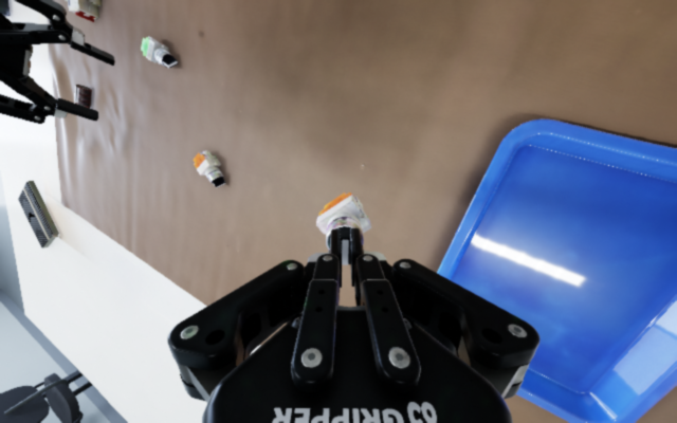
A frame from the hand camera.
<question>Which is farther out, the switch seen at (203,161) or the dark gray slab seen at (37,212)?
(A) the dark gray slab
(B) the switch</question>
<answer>(A) the dark gray slab</answer>
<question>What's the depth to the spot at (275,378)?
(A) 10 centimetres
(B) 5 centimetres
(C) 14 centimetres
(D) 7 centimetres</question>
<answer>(D) 7 centimetres</answer>
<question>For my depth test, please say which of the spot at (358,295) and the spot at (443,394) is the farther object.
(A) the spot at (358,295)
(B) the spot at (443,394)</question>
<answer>(A) the spot at (358,295)</answer>
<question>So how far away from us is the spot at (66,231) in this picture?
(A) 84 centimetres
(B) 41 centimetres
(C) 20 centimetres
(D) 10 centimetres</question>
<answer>(A) 84 centimetres</answer>
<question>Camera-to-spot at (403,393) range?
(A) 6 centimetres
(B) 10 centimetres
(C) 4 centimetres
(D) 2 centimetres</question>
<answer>(A) 6 centimetres</answer>
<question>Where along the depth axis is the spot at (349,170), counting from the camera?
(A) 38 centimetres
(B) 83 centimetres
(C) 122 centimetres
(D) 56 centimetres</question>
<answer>(A) 38 centimetres</answer>
